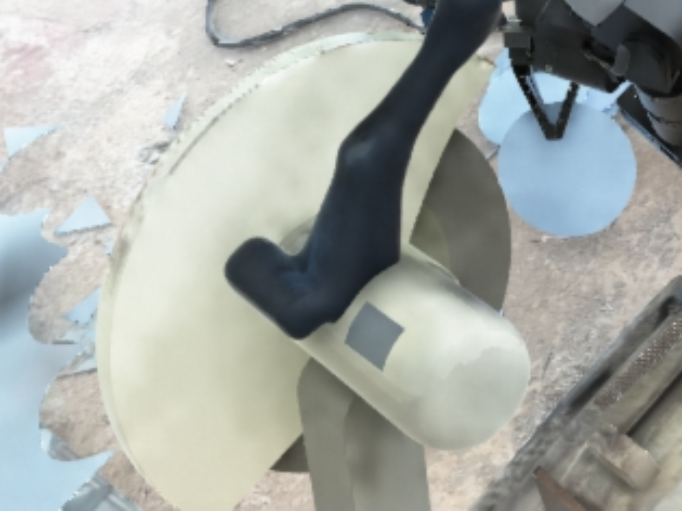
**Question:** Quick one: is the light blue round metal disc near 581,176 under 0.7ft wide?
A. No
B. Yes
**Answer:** B

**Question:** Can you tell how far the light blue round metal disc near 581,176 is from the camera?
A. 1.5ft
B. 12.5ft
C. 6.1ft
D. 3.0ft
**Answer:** C

